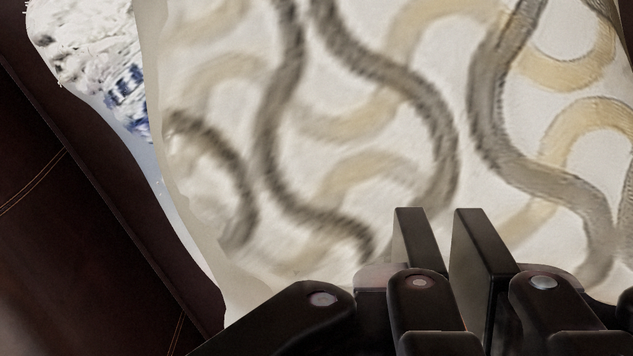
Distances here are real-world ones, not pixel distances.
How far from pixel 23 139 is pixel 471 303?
74.7 cm

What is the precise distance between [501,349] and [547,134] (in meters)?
0.331

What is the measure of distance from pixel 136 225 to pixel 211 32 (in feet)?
1.389

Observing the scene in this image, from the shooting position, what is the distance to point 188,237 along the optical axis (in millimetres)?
711

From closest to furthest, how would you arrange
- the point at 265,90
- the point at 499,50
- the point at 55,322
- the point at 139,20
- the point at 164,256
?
the point at 499,50, the point at 265,90, the point at 139,20, the point at 55,322, the point at 164,256

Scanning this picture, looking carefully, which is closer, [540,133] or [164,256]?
[540,133]

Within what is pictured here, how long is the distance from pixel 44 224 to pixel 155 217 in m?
0.142

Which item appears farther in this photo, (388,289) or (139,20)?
(139,20)

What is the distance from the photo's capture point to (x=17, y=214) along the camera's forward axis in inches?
27.76

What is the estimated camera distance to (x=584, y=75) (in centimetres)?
43.8

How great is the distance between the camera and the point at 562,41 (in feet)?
1.427

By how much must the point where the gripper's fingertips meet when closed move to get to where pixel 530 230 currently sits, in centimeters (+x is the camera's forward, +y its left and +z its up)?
(28.1, -11.3, -1.9)

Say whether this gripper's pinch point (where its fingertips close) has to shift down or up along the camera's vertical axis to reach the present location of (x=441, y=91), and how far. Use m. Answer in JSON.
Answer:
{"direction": "up", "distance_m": 0.073}

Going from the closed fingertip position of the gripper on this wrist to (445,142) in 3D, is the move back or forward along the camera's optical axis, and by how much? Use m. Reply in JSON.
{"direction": "forward", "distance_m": 0.278}

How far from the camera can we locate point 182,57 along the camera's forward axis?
0.510 metres

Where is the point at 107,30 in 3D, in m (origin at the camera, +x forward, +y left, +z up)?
(0.671, 0.207, 0.146)

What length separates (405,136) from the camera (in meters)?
0.457

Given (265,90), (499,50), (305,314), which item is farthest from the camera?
(265,90)

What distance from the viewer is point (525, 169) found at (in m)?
0.443

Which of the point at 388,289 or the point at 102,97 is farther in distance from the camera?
the point at 102,97

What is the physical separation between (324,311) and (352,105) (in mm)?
355

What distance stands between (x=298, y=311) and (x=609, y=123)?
383mm

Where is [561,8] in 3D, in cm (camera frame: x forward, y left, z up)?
(43.5, -15.7, 10.8)

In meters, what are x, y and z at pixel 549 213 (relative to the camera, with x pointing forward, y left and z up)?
(0.447, -0.153, -0.023)

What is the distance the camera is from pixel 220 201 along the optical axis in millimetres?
524

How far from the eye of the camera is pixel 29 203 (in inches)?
28.72

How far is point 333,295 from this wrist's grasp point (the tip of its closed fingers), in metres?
0.057
